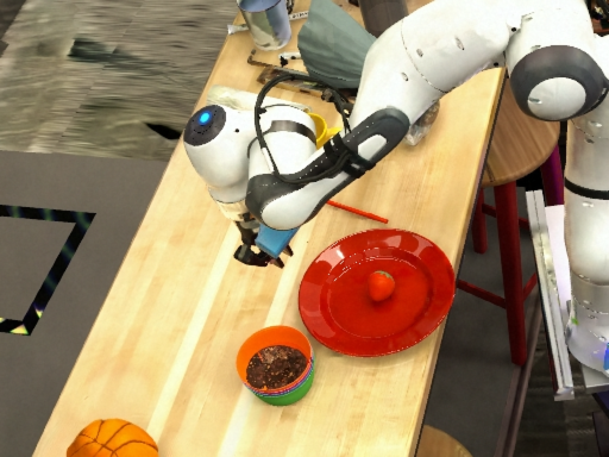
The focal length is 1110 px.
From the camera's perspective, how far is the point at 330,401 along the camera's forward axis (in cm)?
171.1

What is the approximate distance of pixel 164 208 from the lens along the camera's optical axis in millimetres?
2062

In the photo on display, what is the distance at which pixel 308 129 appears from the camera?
1523 mm

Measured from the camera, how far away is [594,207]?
4.932 ft

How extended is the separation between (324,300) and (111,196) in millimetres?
1877

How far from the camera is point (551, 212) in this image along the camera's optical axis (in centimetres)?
208.4

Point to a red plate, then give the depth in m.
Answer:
(390, 321), 1.777 m

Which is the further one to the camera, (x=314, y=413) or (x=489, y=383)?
(x=489, y=383)

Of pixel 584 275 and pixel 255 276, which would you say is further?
pixel 255 276

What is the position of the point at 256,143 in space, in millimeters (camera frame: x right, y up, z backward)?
(-66, 116, -1511)

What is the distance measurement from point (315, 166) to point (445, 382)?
1.520 meters

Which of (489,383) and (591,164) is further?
(489,383)

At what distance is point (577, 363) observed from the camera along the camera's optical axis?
9.095 feet

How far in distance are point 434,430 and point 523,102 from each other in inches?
33.34

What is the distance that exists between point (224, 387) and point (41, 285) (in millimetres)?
1748

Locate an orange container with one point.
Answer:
(263, 336)

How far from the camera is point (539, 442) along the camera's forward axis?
2653 millimetres

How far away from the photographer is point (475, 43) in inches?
52.21

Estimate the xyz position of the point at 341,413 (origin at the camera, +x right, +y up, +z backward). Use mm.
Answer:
(57, -283, -1692)
